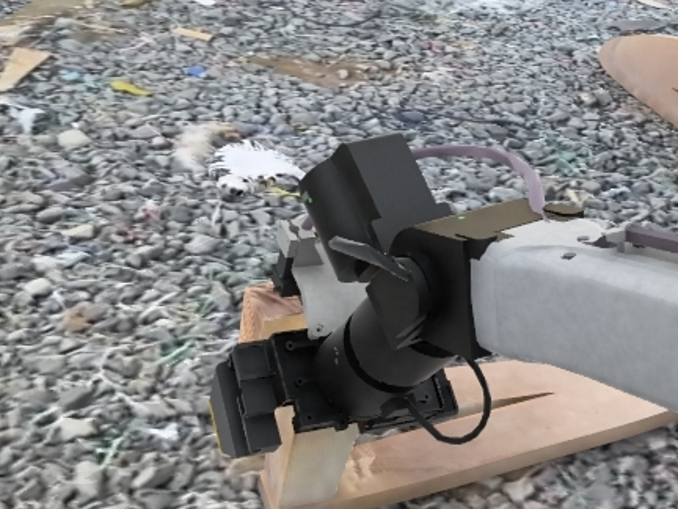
<question>Is the white jagged-edged scrap at pixel (236, 179) more distant from the camera than 2000 millimeters?</question>
<answer>No.</answer>
<question>how far away is point (330, 126) from the camera in this shot
(in mm) Answer in a sentence.</question>
<answer>From the viewpoint of this photo, point (330, 126) is 1284 millimeters away.</answer>
<question>How far apart are the white jagged-edged scrap at pixel (236, 179) and point (452, 247) in real space, point to point, in mm? Answer in a sentence.</question>
<answer>Between the white jagged-edged scrap at pixel (236, 179) and point (452, 247), the distance is 676 millimeters.</answer>
